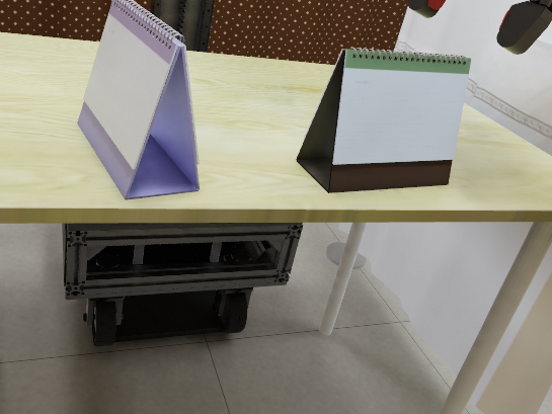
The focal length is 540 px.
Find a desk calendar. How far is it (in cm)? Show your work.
Pixel: (352, 127)
Edges: (377, 190), (387, 49)
Size in pixels = sqrt((387 - 377)^2 + (190 - 49)^2) = 141 px
Physical size ≈ 17.1 cm
Distance = focal length * physical size / size in pixels = 540 * 17.1 / 141 = 65.5 cm
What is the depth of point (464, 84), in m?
0.684
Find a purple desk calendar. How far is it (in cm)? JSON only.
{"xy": [125, 88], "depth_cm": 57.6}
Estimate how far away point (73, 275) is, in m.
1.106
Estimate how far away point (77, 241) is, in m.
1.069
